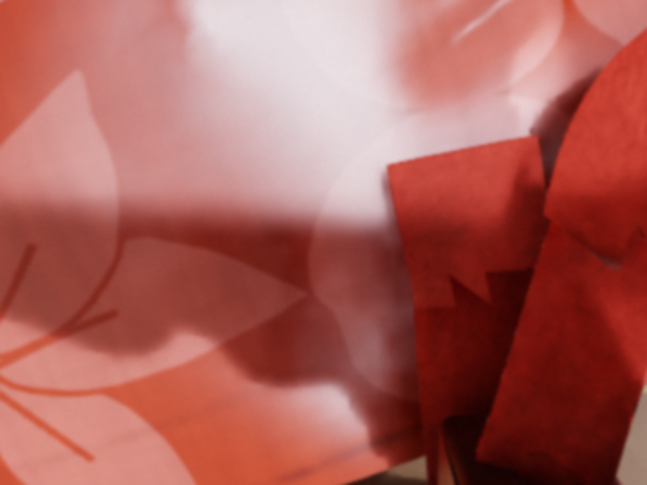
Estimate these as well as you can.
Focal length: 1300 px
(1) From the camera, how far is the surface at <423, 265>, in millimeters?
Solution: 158 millimeters.
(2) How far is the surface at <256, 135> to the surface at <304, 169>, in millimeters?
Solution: 7 millimeters.
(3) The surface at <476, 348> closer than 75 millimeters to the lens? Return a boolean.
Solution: False
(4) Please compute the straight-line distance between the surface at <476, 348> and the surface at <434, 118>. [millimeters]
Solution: 29 millimeters.
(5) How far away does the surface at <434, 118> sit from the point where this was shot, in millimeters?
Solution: 157 millimeters.
